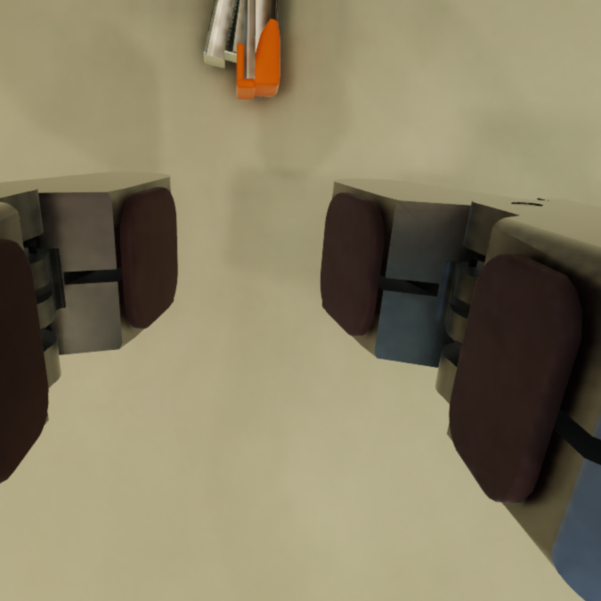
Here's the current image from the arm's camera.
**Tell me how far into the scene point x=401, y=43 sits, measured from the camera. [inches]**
9.2 in.

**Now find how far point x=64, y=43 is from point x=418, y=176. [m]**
0.151 m.

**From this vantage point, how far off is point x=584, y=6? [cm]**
24.0 cm.

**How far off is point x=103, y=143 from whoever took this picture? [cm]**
22.2 cm.

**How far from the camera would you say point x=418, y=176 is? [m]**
0.238 m.

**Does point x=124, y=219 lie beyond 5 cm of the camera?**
Yes.

